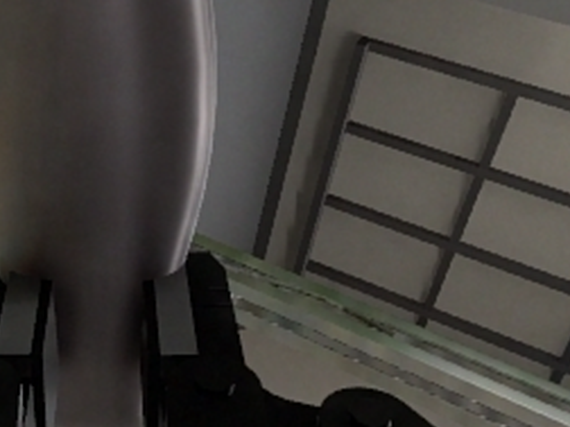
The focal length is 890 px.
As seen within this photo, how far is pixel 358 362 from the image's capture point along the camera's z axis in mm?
513

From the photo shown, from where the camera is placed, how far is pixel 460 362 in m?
0.51

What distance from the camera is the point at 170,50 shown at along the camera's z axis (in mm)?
108

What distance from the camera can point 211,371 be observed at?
4.42 inches

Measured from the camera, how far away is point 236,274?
1.710 feet

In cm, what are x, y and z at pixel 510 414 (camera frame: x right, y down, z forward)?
(11.3, 10.4, 49.1)

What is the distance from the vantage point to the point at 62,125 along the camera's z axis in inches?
4.36

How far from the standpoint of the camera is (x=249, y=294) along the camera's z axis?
51.7 cm

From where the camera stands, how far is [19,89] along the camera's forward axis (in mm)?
108

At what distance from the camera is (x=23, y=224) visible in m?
0.12

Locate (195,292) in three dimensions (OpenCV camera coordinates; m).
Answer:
(-0.014, 0.012, 0.137)

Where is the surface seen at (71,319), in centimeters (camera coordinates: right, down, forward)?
(-3.3, 1.7, 13.5)
